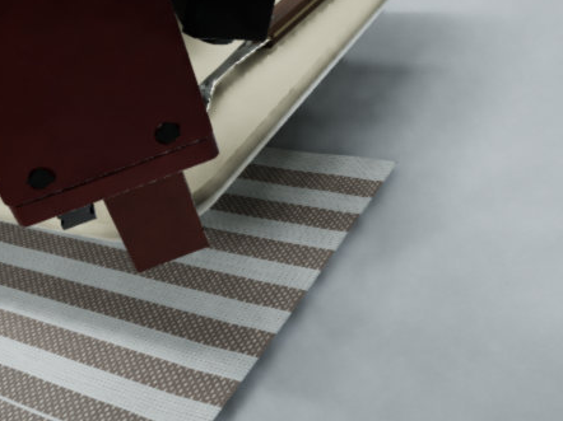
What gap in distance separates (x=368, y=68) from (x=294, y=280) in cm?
16.8

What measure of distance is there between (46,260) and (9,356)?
0.056m

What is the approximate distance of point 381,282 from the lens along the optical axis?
1.051 ft

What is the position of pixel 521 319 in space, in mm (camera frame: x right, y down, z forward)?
(79, 36, 290)

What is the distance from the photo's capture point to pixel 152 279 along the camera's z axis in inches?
13.75

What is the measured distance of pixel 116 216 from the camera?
0.253 meters

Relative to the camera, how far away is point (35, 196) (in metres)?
0.168

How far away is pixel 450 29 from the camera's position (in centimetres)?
46.7

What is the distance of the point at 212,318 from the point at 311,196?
0.244 ft

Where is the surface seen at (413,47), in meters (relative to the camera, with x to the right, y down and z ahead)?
(0.071, -0.088, 0.460)

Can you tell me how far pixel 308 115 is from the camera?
429 mm

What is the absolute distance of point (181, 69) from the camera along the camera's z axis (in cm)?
16.0

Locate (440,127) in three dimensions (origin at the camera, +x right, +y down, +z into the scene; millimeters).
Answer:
(72, -38, 392)

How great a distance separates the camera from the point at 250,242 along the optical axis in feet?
1.156

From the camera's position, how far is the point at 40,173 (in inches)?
6.50
